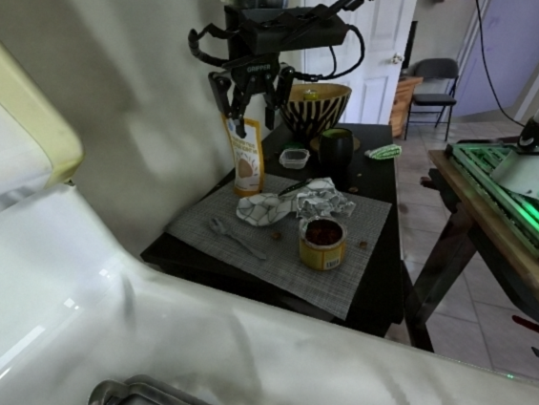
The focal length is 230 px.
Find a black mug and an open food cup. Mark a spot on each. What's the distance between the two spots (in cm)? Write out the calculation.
Black mug: at (337, 159), depth ≈ 64.3 cm
Open food cup: at (331, 261), depth ≈ 39.8 cm
Gap in the image plane ≈ 25.2 cm
Depth gap = 64.3 − 39.8 = 24.5 cm
Total distance = √(gap in the image plane² + depth gap²) = √(25.2² + 24.5²) = 35.1 cm
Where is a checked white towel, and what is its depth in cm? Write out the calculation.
Pixel: (321, 194)
Edge pixels: (236, 209), (343, 194)
Apparent size = √((343 − 236)² + (209 − 194)²) = 108 px
Actual size ≈ 25.8 cm
Distance = focal length × actual size ÷ apparent size = 230 × 25.8 ÷ 108 = 54.9 cm
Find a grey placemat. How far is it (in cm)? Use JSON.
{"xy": [196, 223], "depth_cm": 53.4}
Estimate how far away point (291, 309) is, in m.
0.471
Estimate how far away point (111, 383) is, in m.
0.130
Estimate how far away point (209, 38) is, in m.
0.561
